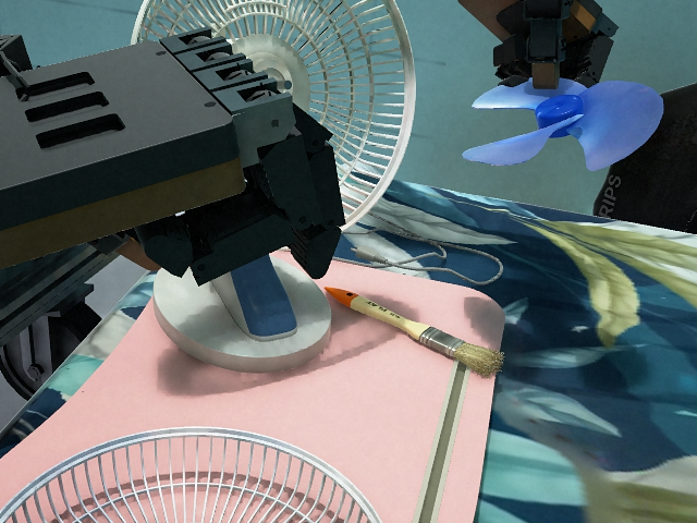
Q: Range to the blue fan blade @ (x=604, y=131)? In centimetres, please.
A: 79.1 cm
Q: Depth to the grey power cord @ (x=362, y=250), please. In centimetres, please.
A: 103.2 cm
Q: Estimate the camera's range to the paint brush @ (x=448, y=342). In centimetres, please.
A: 85.9 cm
Q: how far away is the electric fan @ (x=284, y=59) from the camera in this shot
In centimetres, please.
A: 76.3 cm
